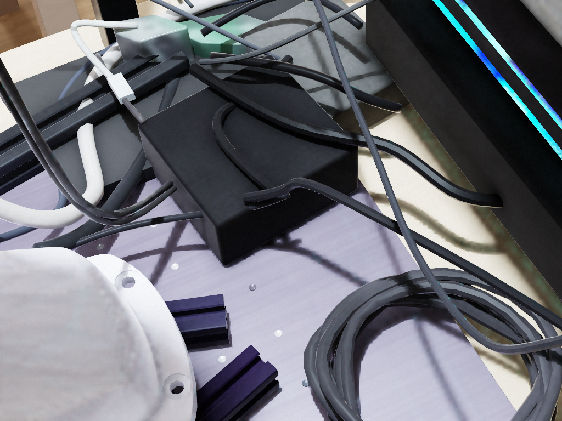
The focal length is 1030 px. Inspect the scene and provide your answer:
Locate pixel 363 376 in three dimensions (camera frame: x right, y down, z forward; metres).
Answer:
(0.053, 0.106, 0.653)

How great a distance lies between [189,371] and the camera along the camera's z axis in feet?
1.994

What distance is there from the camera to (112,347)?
1.827 ft

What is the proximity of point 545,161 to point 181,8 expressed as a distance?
13.24 inches

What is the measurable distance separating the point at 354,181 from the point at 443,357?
142mm

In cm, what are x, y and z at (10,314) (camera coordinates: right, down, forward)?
(-14.0, 5.4, 53.1)

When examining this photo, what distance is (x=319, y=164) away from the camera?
2.251ft

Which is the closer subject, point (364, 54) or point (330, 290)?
point (330, 290)

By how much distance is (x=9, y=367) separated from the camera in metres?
0.516

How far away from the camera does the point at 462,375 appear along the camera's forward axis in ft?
2.129

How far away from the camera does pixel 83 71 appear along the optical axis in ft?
2.624

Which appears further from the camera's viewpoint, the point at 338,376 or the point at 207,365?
the point at 207,365

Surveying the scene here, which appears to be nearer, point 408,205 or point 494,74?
point 494,74

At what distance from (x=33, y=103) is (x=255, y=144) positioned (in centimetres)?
19.4

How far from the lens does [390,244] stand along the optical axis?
70.8cm

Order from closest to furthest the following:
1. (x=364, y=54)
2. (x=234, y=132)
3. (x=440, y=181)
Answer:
(x=440, y=181) < (x=234, y=132) < (x=364, y=54)

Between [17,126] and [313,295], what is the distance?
254 millimetres

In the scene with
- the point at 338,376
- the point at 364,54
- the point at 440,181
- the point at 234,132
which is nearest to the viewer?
the point at 338,376

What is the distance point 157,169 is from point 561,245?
0.944 feet

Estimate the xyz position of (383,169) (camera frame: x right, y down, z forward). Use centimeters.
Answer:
(5.8, -2.3, 58.4)

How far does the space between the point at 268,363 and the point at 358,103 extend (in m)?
0.216

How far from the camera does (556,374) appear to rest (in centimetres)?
60.5

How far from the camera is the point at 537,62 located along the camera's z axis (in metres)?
0.622
